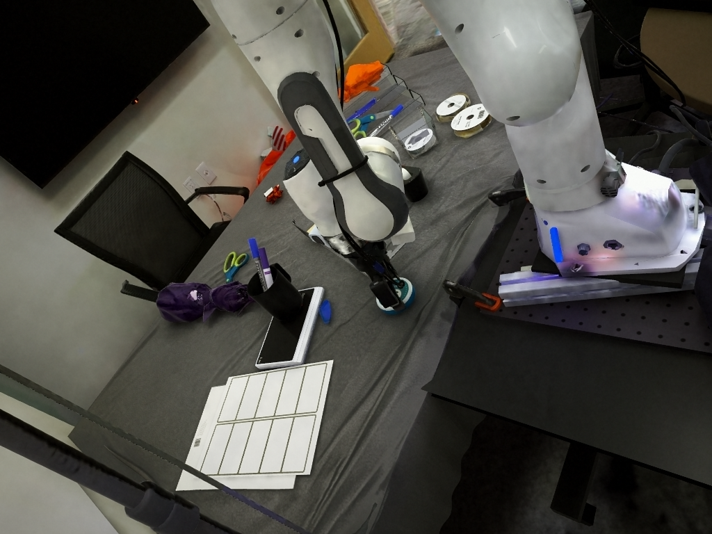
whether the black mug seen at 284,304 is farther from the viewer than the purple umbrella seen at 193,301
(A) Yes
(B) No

B

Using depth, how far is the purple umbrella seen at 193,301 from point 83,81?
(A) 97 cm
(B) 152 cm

B

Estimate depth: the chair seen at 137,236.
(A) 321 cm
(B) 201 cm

B

